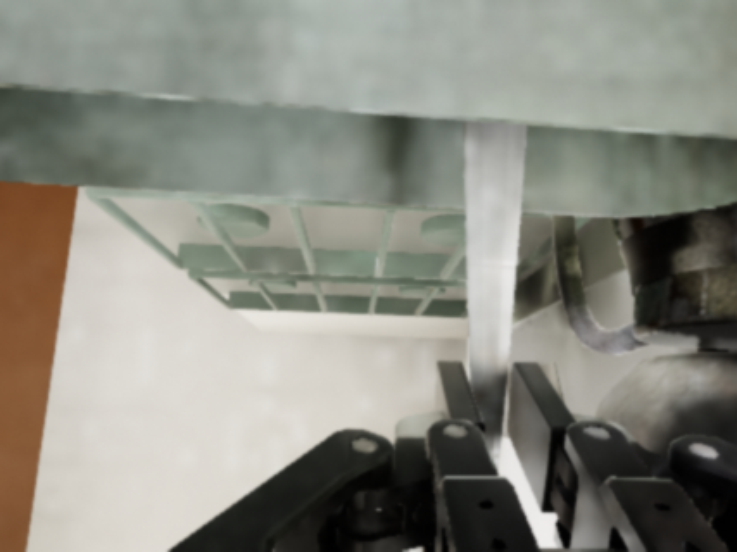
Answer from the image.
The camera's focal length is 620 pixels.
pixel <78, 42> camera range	14.6cm.
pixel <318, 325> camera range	174.8cm.
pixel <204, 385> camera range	191.8cm.
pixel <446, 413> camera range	14.1cm.
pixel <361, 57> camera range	15.0cm.
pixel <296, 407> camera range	191.1cm.
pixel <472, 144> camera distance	17.5cm.
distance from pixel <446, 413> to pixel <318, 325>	161.9cm.
